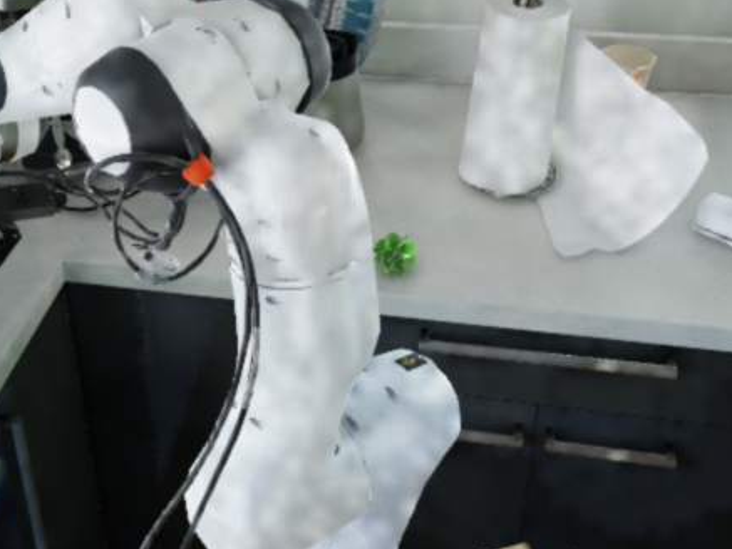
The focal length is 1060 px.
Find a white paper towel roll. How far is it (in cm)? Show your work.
Location: (607, 144)
Opposite edges: (478, 53), (653, 229)
Size in pixels = sqrt((653 - 478)^2 + (229 - 53)^2) = 248 px
True size ≈ 34.0 cm
Depth = focal length * true size / size in pixels = 1060 * 34.0 / 248 = 145.3 cm
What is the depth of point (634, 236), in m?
1.452
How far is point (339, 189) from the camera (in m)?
0.750
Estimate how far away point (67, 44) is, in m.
0.857
